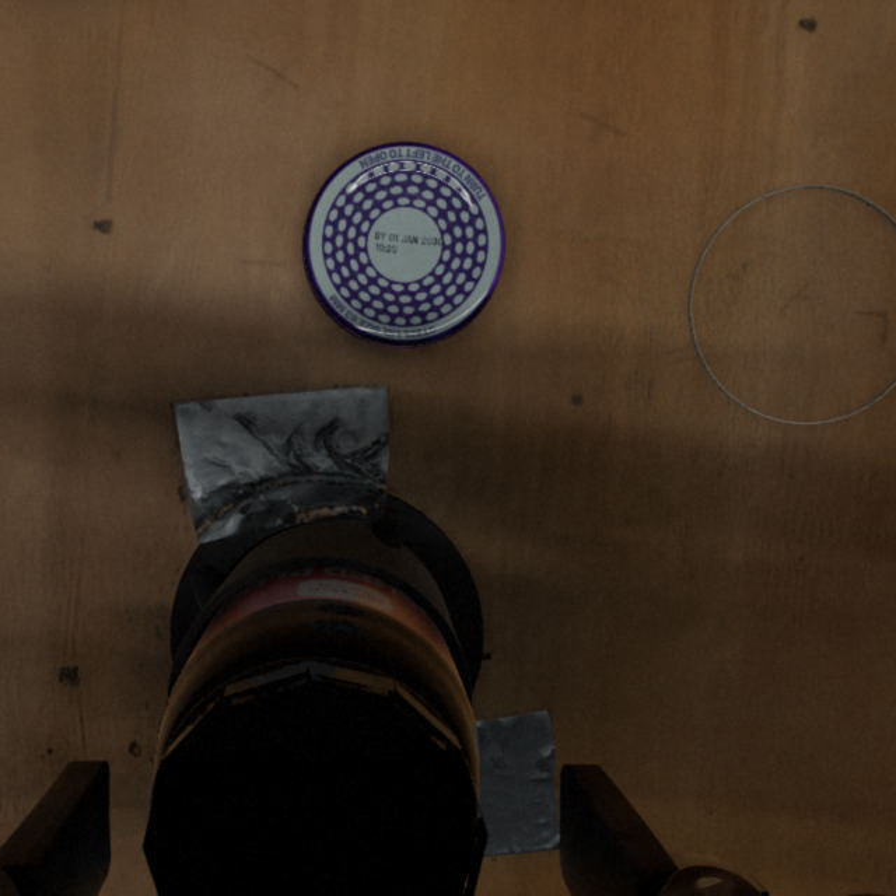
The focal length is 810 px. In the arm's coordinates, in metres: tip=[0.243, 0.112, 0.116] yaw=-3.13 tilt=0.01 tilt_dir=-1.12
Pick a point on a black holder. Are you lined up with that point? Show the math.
Black holder: pixel (413, 553)
Where the gripper would land: (337, 636)
Error right in the picture ≈ 0.025 m
Error up in the picture ≈ 0.029 m
Picture right, in the arm's axes = (cos(yaw), sin(yaw)) = (cos(-3.13), sin(-3.13)) = (-1.000, -0.012)
Picture up, in the arm's axes = (-sin(yaw), cos(yaw)) = (0.012, -1.000)
Move = error right * picture right + error up * picture up = 0.025 * (-1.000, -0.012) + 0.029 * (0.012, -1.000) = (-0.025, -0.029) m
Goal = tip + move = (0.243, 0.112) + (-0.025, -0.029) = (0.218, 0.083) m
Distance to move = sqrt((-0.025)^2 + (-0.029)^2) = 0.038 m
Lined up (within 0.02 m)? 0.038 >= 0.02, so no
